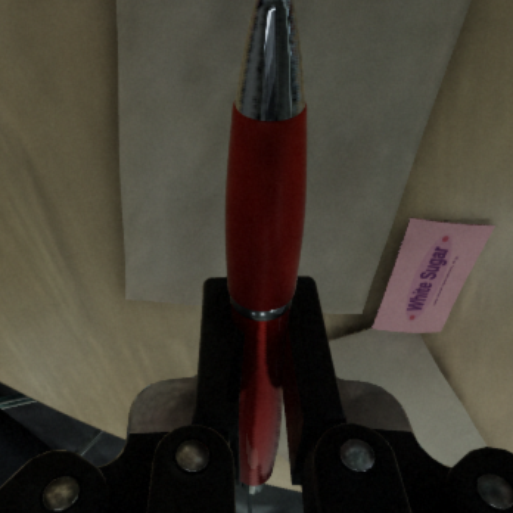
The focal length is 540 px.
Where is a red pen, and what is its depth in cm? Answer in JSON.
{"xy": [277, 177], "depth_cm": 7.7}
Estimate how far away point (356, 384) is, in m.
0.097
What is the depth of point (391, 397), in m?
0.095
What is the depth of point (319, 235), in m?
0.219
